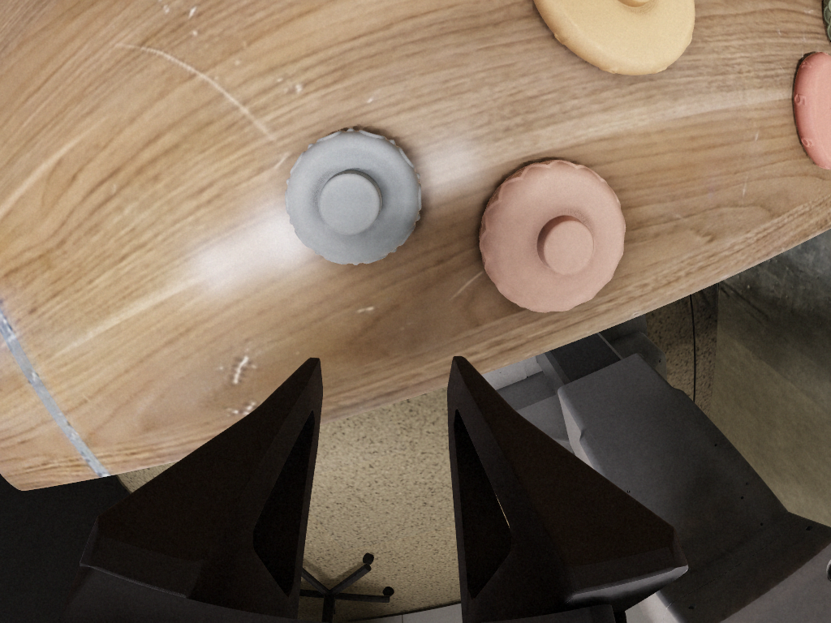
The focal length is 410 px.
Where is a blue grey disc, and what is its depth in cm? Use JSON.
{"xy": [342, 219], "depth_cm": 16.2}
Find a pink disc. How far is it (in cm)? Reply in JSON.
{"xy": [543, 210], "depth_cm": 17.4}
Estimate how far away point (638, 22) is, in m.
0.136
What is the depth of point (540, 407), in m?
0.866
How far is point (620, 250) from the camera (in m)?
0.184
